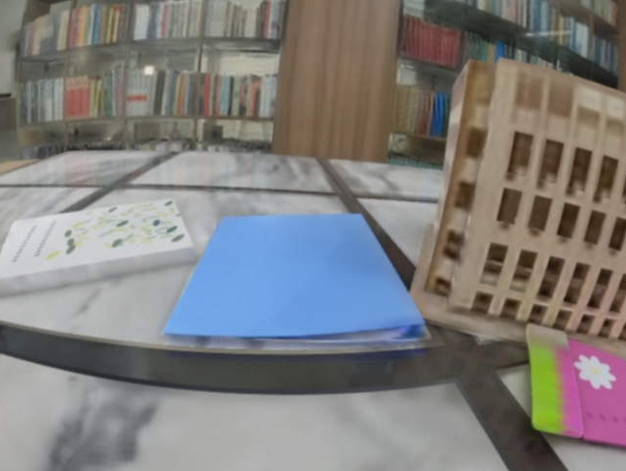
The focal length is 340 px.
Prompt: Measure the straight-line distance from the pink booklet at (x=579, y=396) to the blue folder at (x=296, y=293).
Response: That's roughly 11.3 inches.

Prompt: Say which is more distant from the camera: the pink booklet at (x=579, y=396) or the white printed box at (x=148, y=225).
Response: The white printed box is the more distant one.

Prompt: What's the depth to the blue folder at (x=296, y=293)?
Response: About 13.0 inches.

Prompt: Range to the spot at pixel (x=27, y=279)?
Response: Depth: 10.9 inches.

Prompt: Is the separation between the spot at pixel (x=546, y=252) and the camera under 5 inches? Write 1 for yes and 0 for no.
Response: 0

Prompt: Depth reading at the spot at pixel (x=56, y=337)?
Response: Maybe 9.1 inches.

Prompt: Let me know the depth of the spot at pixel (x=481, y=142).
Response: Roughly 11.8 inches.

